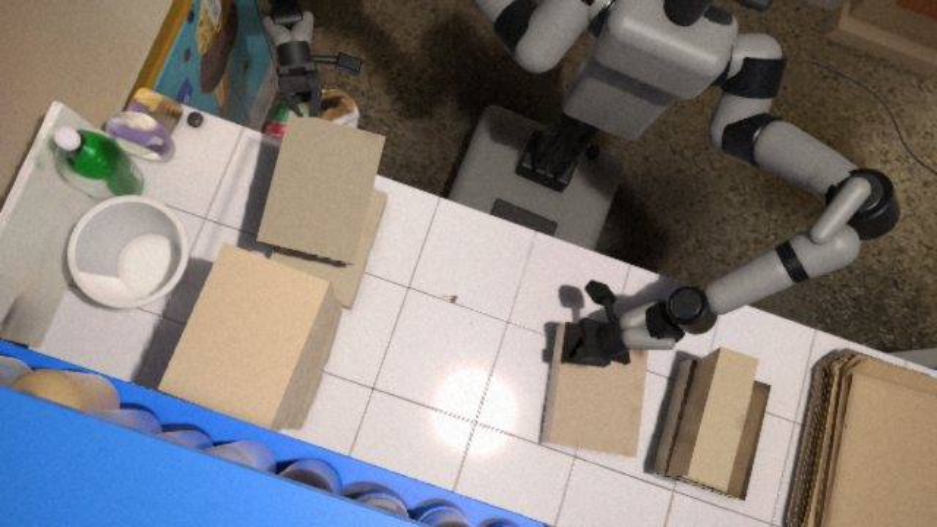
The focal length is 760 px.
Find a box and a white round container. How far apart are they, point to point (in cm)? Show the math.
Box: at (318, 169), depth ≈ 124.5 cm
White round container: at (128, 243), depth ≈ 138.6 cm
Gap in the image plane ≈ 39.5 cm
Depth gap = 138.6 - 124.5 = 14.1 cm
Total distance = √(gap in the image plane² + depth gap²) = √(39.5² + 14.1²) = 41.9 cm
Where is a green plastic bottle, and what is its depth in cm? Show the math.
Position in the image: (104, 182)
Edges: (80, 188), (122, 149)
Size in the image = √((122 - 80)² + (188 - 149)²) = 57 px
True size ≈ 9.2 cm
Depth = focal length · true size / size in the image = 760 · 9.2 / 57 = 122.7 cm
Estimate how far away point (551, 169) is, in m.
2.14
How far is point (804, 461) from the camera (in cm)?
145.6
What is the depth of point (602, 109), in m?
1.44
